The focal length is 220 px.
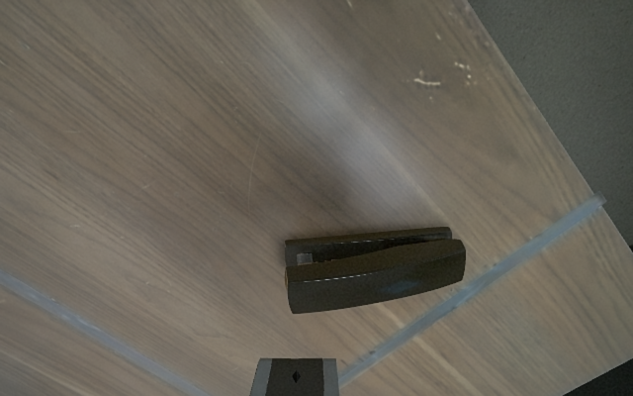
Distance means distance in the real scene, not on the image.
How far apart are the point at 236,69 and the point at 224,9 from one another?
0.129ft

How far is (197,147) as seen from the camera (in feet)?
0.62

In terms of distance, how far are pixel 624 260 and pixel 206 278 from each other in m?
0.42

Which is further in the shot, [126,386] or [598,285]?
[126,386]

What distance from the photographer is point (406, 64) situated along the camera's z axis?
0.17 metres

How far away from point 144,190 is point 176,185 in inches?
1.16

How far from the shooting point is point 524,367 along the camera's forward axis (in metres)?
0.26

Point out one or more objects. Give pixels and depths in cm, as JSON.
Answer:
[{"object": "black stapler", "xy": [405, 266], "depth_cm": 16.6}]

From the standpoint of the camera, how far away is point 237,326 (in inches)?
9.64

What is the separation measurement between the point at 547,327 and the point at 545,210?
0.473 feet

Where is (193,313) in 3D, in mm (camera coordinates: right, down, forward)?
(-133, 124, 240)

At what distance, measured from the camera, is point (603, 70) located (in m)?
0.95

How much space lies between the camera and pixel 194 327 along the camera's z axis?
0.24 meters

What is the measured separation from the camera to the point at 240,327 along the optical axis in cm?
24.5

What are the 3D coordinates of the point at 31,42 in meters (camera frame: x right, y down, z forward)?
(-0.214, -0.117, 0.167)

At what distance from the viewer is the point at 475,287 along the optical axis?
0.760ft

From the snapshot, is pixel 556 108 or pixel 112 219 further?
pixel 556 108

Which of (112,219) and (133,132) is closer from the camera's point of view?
(133,132)
